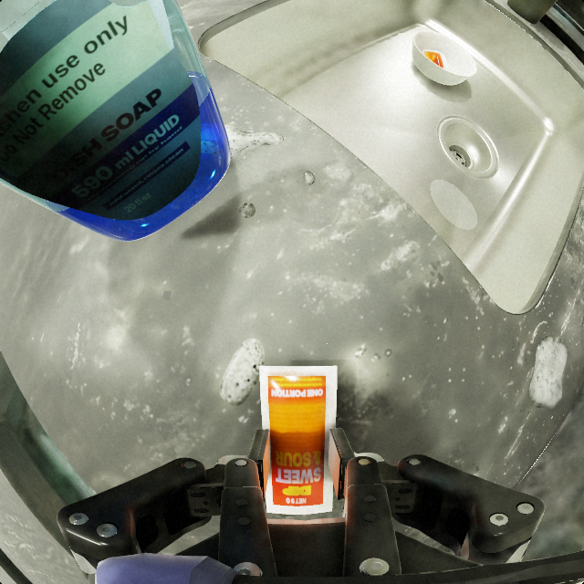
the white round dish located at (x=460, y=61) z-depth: 319 millimetres.
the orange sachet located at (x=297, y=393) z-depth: 131 millimetres.
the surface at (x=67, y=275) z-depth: 168 millimetres.
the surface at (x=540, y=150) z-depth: 326 millimetres.
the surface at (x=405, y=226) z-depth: 170 millimetres.
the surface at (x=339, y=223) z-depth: 170 millimetres.
